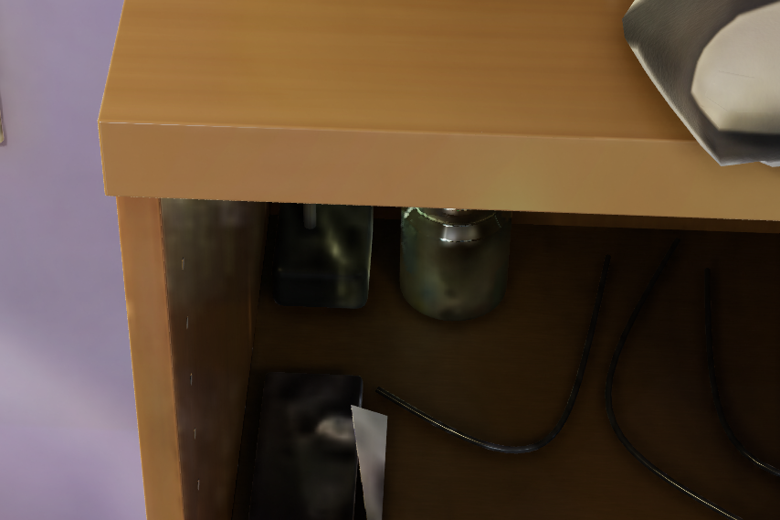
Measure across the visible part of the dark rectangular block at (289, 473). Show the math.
True size ≈ 5.2 cm
Endpoints: (254, 469), (356, 482)
Apparent size = √((356 − 254)² + (482 − 469)²) = 103 px
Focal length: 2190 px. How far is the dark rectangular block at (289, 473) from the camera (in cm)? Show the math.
Depth = focal length × true size / apparent size = 2190 × 5.2 / 103 = 110.6 cm
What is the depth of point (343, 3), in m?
0.775
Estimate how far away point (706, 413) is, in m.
1.153
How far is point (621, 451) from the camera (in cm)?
113.4
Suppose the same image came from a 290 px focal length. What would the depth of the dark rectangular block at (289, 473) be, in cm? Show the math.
Depth = focal length × true size / apparent size = 290 × 5.2 / 103 = 14.6 cm
